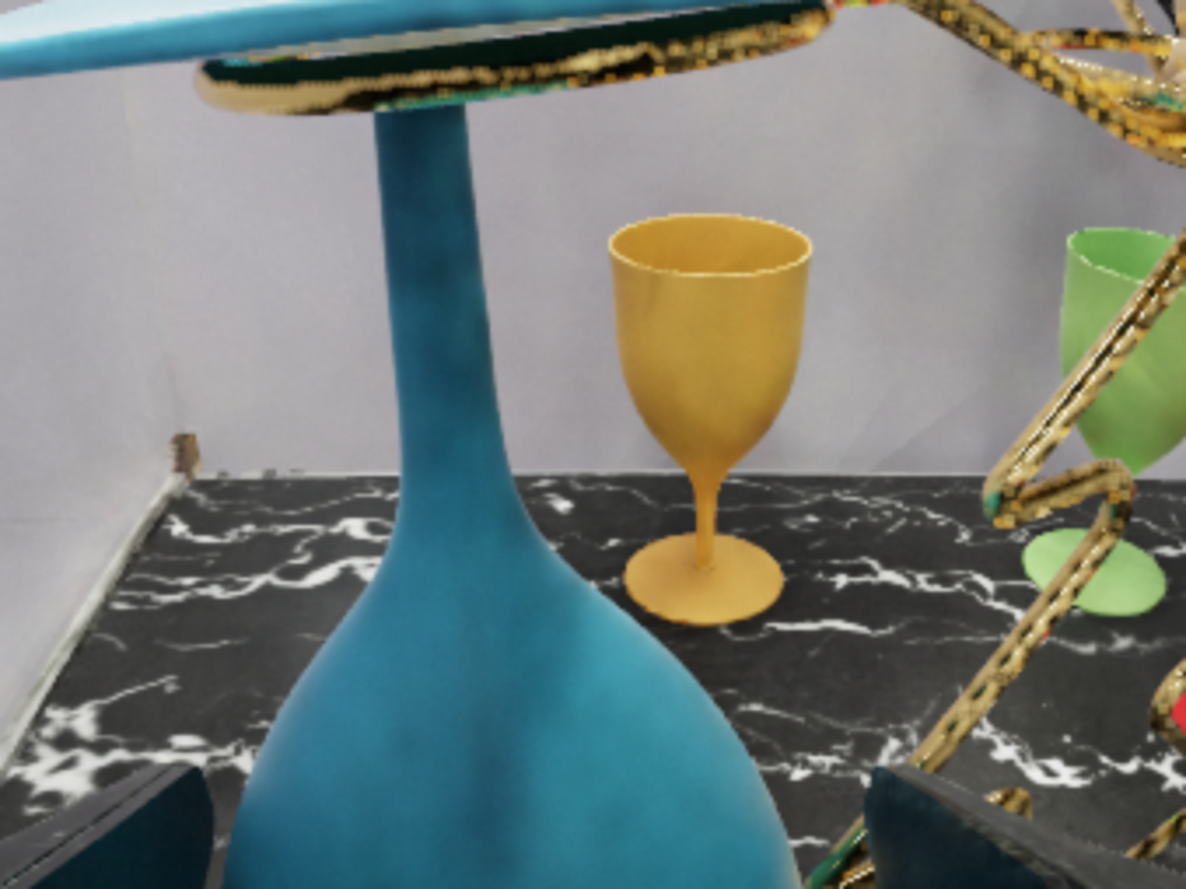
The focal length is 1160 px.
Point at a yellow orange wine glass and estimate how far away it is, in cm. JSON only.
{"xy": [669, 278], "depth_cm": 42.9}
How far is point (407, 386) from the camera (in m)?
0.098
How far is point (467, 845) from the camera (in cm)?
10.6
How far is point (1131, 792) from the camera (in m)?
0.422
